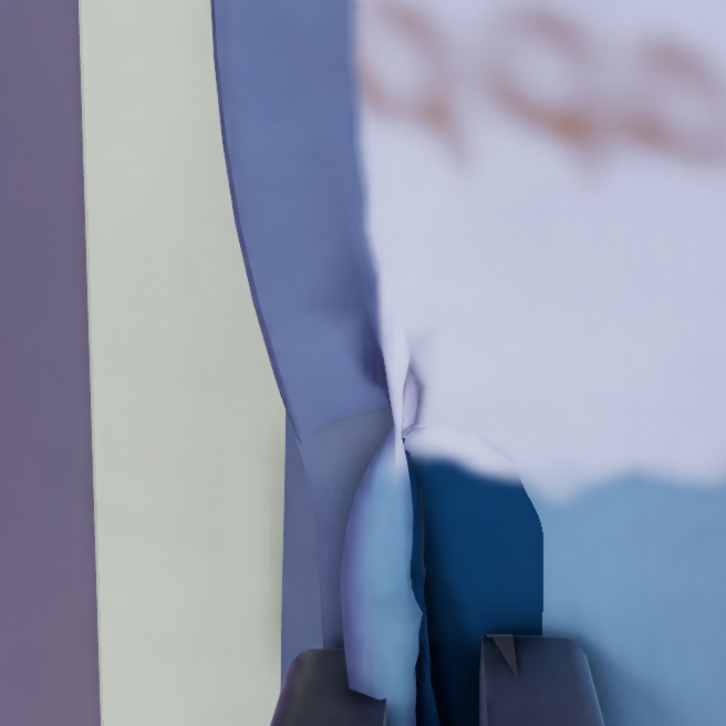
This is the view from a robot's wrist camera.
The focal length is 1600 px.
Pick the nearer of the spot at [273, 350] and the spot at [144, 649].
I'd say the spot at [273, 350].
what depth is the spot at [292, 553] at
In mm, please.
Roughly 211 millimeters.
Looking at this photo, what's the depth of the spot at [495, 640]? In mm, please.
99 millimeters or so.
Estimate depth: the spot at [283, 186]. In mm, please.
Roughly 102 millimeters from the viewpoint.
At what distance from the camera does the spot at [433, 468] appear? In mm, please.
The camera is 103 millimeters from the spot at [433, 468].
Depth of the spot at [714, 170] from the viewer? In mm, please.
About 96 millimeters.
